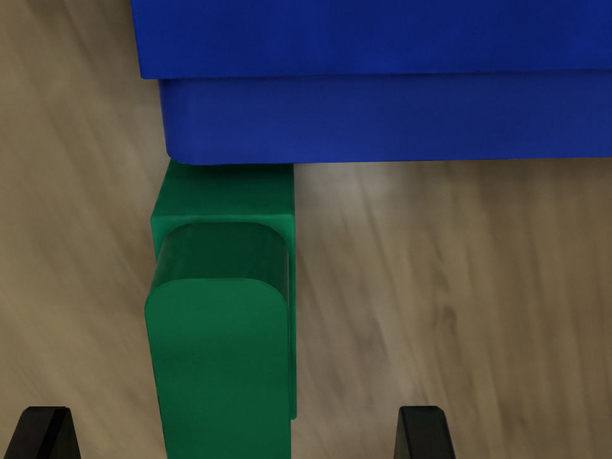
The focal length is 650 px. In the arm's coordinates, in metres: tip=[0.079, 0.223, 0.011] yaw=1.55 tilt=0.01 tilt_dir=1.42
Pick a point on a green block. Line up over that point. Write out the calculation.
Green block: pixel (209, 292)
Where the gripper would land: (244, 362)
Offset right in the image ≈ -0.005 m
Offset up in the image ≈ 0.018 m
Image right, in the arm's axes = (cos(yaw), sin(yaw)) = (cos(1.55), sin(1.55)) = (0.021, 1.000)
Image up, in the arm's axes = (-sin(yaw), cos(yaw)) = (-1.000, 0.021)
Move = offset right · image right + offset up · image up = -0.005 · (0.021, 1.000) + 0.018 · (-1.000, 0.021) = (-0.018, -0.005) m
Goal = tip + move = (0.079, 0.223) + (-0.018, -0.005) = (0.061, 0.218) m
Distance to move = √((-0.018)² + (-0.005)²) = 0.019 m
Lined up before the move (within 0.02 m)? 0.019 < 0.02, so yes
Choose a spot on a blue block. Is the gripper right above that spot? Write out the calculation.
Blue block: pixel (437, 85)
Where the gripper would land: (244, 362)
Offset right in the image ≈ 0.039 m
Offset up in the image ≈ 0.048 m
Image right, in the arm's axes = (cos(yaw), sin(yaw)) = (cos(1.55), sin(1.55)) = (0.021, 1.000)
Image up, in the arm's axes = (-sin(yaw), cos(yaw)) = (-1.000, 0.021)
Move = offset right · image right + offset up · image up = 0.039 · (0.021, 1.000) + 0.048 · (-1.000, 0.021) = (-0.047, 0.040) m
Goal = tip + move = (0.079, 0.223) + (-0.047, 0.040) = (0.032, 0.263) m
Distance to move = √((-0.047)² + 0.040²) = 0.062 m
Lined up (within 0.02 m)? 0.062 ≥ 0.02, so no
